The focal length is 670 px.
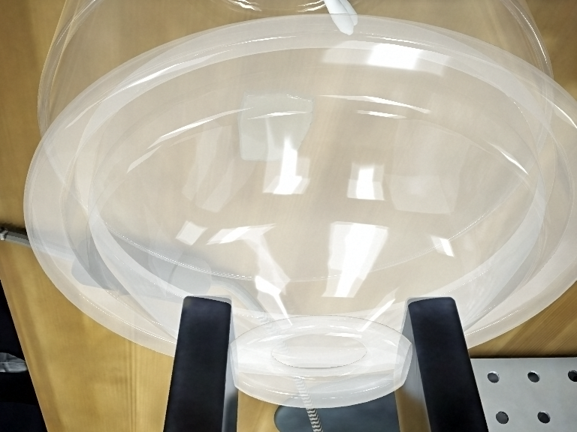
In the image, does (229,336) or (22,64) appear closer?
(229,336)

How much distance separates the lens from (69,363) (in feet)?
1.37

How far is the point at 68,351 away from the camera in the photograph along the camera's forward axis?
15.87 inches

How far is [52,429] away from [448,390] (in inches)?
19.26

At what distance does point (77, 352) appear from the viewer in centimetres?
40.4

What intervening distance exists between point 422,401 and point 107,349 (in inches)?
13.55

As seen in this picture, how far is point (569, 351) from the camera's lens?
42.2cm

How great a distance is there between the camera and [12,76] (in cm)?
23.0

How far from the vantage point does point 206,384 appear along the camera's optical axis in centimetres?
8.7

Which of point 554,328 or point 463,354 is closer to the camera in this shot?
point 463,354

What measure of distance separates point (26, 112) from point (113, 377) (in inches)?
9.46

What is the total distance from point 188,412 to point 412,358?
32 mm

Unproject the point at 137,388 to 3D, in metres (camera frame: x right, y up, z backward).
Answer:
(-0.102, -0.116, -0.451)

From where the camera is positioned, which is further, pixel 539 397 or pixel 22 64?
pixel 539 397

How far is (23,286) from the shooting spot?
341mm

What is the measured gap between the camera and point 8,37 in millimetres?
217

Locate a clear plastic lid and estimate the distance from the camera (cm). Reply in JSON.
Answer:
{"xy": [329, 250], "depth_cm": 8.9}

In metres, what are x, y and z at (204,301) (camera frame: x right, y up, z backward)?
(-0.012, -0.013, -0.098)
